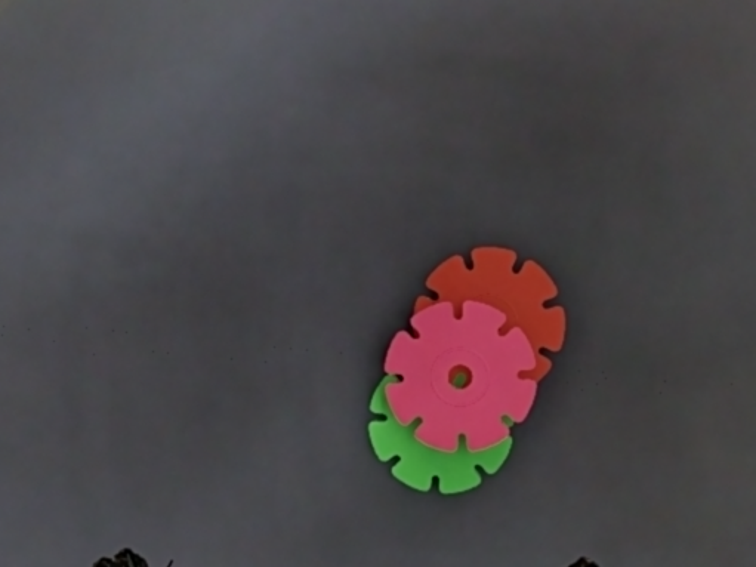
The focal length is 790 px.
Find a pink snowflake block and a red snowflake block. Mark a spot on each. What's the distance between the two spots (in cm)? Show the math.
Pink snowflake block: pixel (490, 351), depth ≈ 16.8 cm
Red snowflake block: pixel (546, 332), depth ≈ 16.9 cm
Gap across the image ≈ 1.3 cm
Depth gap = 16.9 - 16.8 = 0.1 cm
Distance = √(gap across the image² + depth gap²) = √(1.3² + 0.1²) = 1.3 cm
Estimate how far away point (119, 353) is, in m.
0.194
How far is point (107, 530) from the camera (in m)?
0.200
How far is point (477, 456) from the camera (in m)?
0.175
